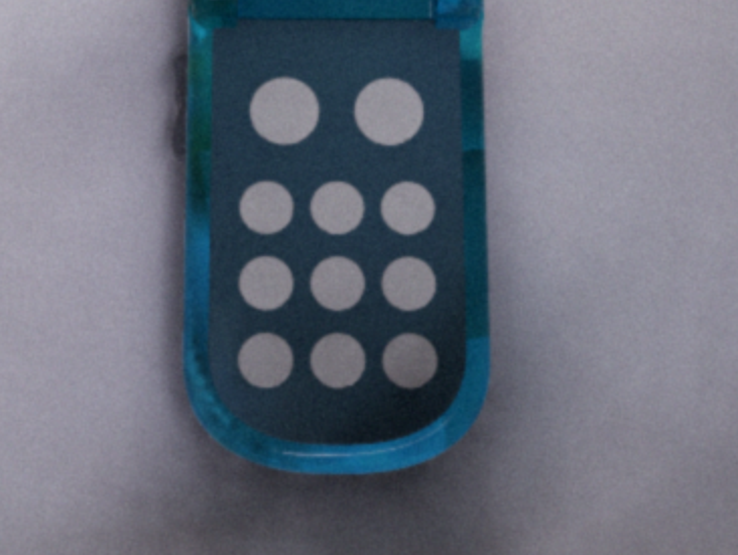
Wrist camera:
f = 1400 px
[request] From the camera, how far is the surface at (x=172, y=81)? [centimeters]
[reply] Depth: 26.1 centimeters.
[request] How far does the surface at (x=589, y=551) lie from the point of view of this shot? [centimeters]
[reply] Looks like 25.1 centimeters.
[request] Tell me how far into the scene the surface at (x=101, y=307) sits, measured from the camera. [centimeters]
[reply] It's roughly 25.3 centimeters from the lens.
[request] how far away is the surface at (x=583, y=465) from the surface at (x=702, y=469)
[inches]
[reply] Close to 0.8 inches.
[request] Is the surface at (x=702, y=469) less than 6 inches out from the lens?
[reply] no
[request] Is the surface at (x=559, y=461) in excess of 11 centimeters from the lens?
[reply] yes
